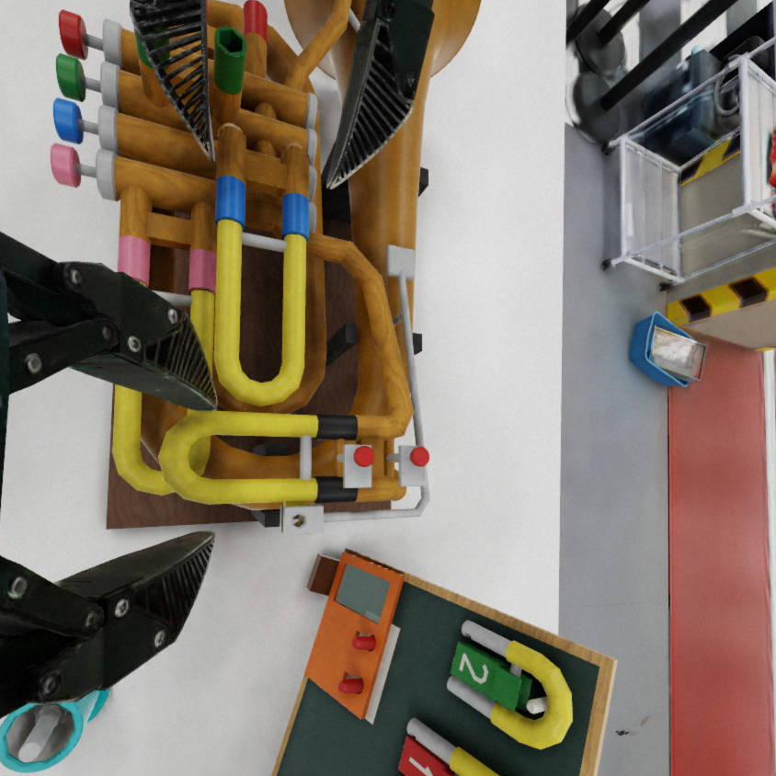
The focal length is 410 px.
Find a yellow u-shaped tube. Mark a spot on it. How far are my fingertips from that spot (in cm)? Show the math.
Where the fingertips would meet: at (212, 470), depth: about 19.9 cm
Yellow u-shaped tube: at (218, 419), depth: about 19.9 cm
Forward = object depth - fingertip depth = 19.9 - 19.9 = 0.0 cm
Right of the fingertips: about 0.3 cm
Down from the fingertips: about -2.4 cm
Straight-line distance = sqrt(forward^2 + right^2 + down^2) = sqrt(0.0^2 + 0.3^2 + (-2.4)^2) = 2.4 cm
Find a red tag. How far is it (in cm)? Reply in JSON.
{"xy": [421, 760], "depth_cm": 25.1}
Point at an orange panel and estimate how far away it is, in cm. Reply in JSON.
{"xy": [336, 657], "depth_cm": 32.5}
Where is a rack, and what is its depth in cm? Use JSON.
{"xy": [652, 247], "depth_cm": 157.0}
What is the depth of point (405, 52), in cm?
18.1
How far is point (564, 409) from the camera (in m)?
1.593
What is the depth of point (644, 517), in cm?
173.8
